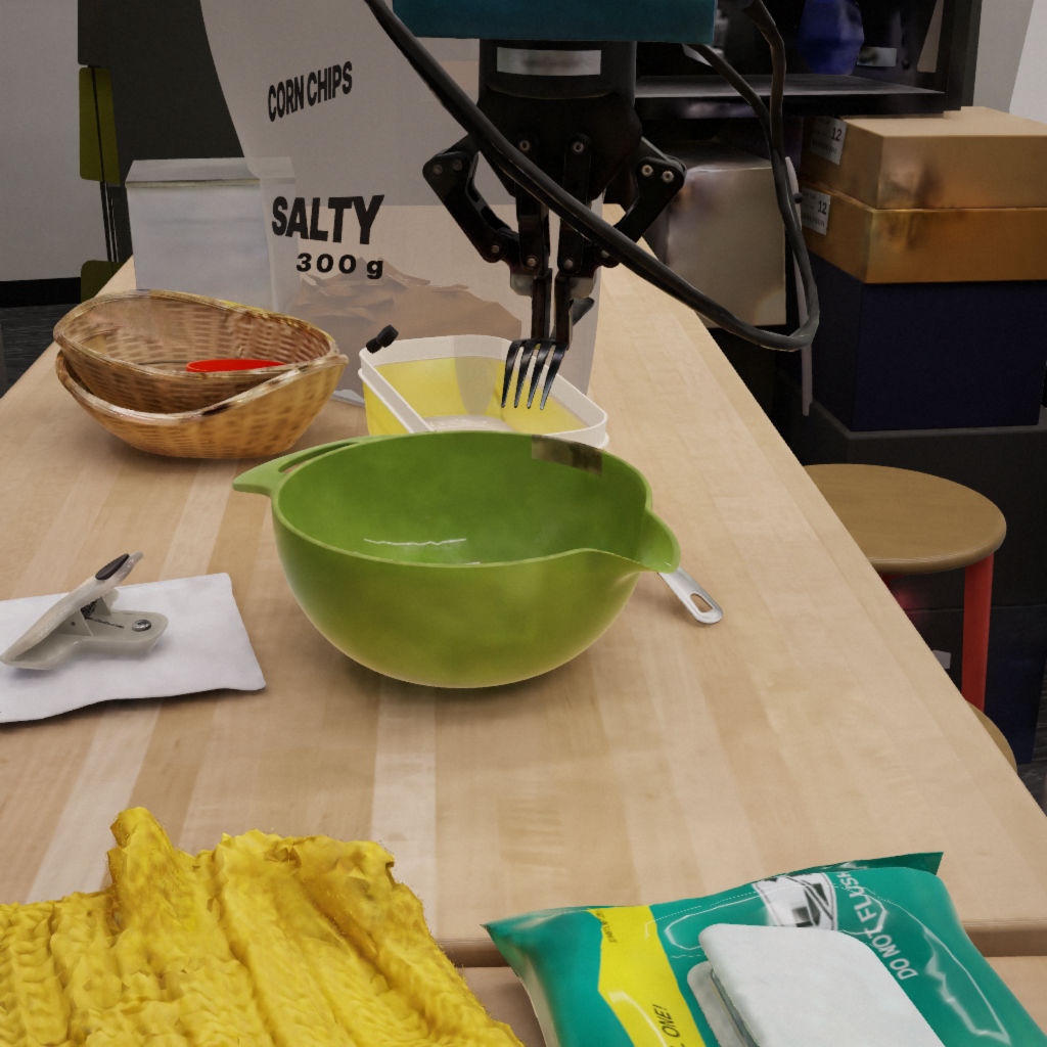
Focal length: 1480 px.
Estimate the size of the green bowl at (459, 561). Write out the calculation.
Real size ≈ 18.6 cm
Edge pixels: (283, 571), (678, 543)
Size in the image = √((678 - 283)² + (571 - 543)²) = 396 px
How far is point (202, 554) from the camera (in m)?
0.886
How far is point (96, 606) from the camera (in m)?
0.773
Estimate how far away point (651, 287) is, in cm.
154.1
